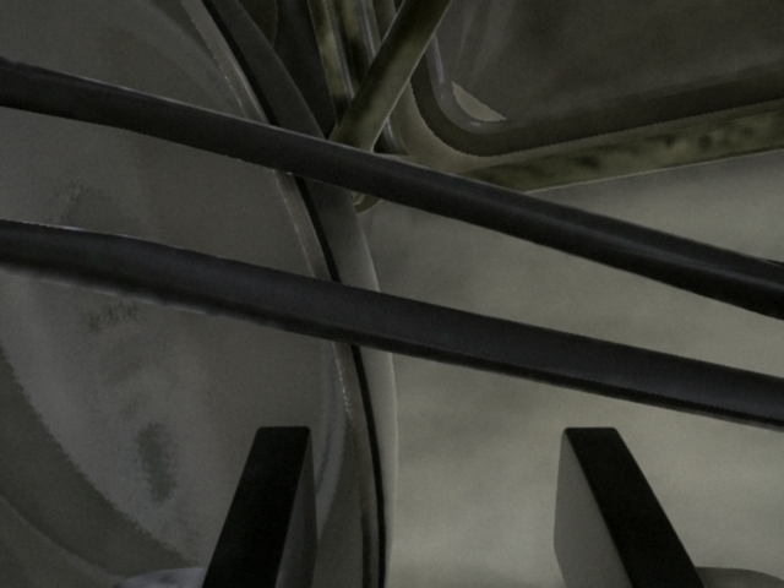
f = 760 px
Q1. Tell me if the spot at (578,321) is further right than the fingers. (Y/N)
A1. Y

Q2. Tell me if the grate seen at (578,164) is further right than the fingers. (Y/N)
A2. Y

Q3. Tell me if the spot at (529,458) is further right than the fingers. (Y/N)
A3. Y

